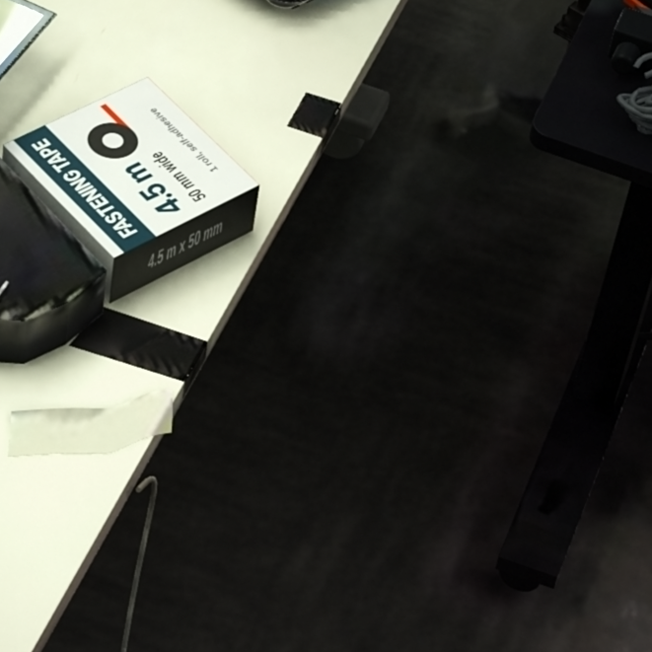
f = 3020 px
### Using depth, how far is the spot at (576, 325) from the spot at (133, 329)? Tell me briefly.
Estimated: 122 cm.

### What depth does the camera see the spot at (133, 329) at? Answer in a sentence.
It's 254 cm away.

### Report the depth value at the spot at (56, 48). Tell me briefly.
276 cm.

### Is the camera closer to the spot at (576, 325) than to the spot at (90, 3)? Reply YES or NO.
NO

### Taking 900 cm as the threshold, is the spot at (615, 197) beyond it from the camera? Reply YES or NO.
NO

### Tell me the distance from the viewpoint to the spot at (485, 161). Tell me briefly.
Roughly 384 cm from the viewpoint.

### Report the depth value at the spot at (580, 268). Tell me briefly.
Roughly 373 cm from the viewpoint.

